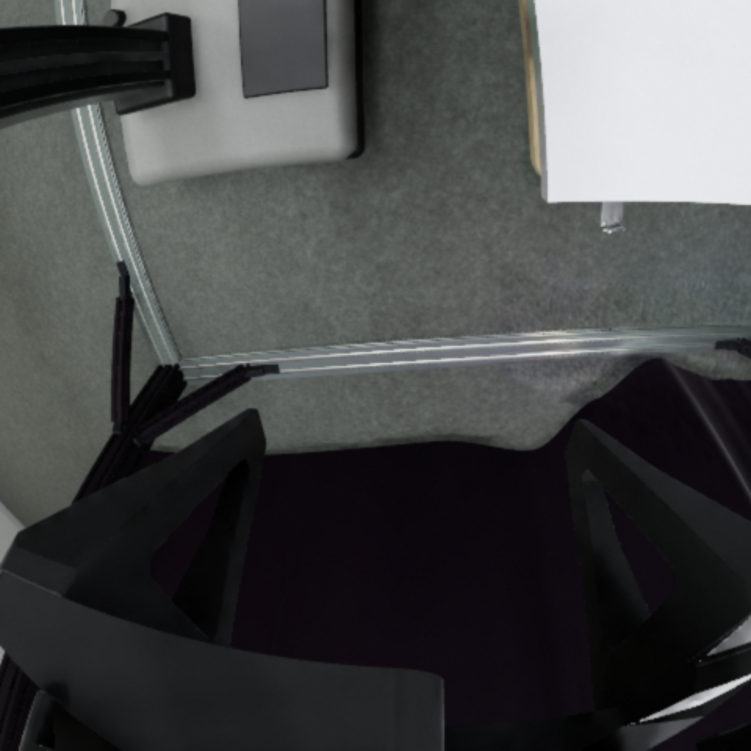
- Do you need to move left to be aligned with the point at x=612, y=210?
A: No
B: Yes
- A
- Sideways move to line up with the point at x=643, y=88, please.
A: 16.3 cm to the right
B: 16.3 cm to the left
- A
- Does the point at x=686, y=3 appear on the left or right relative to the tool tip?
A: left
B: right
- B
